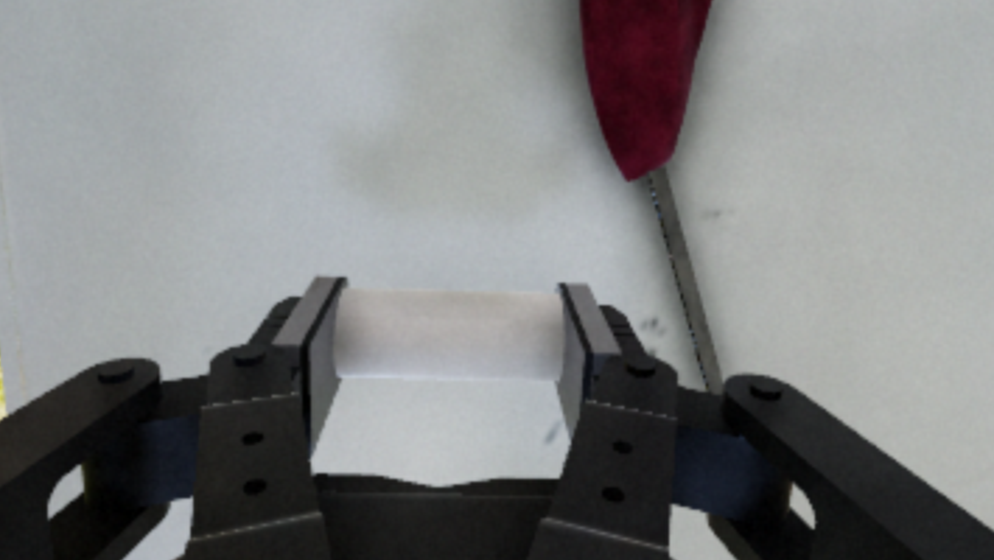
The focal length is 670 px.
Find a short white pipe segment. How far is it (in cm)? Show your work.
Location: (525, 351)
Opposite edges: (336, 331), (565, 337)
Size in the image = √((565 - 336)² + (337 - 331)²) = 229 px
True size ≈ 4.7 cm
Distance = focal length · true size / size in the image = 670 · 4.7 / 229 = 13.8 cm
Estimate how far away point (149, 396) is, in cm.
10.0
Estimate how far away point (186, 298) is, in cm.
21.6
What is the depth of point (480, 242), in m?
0.215
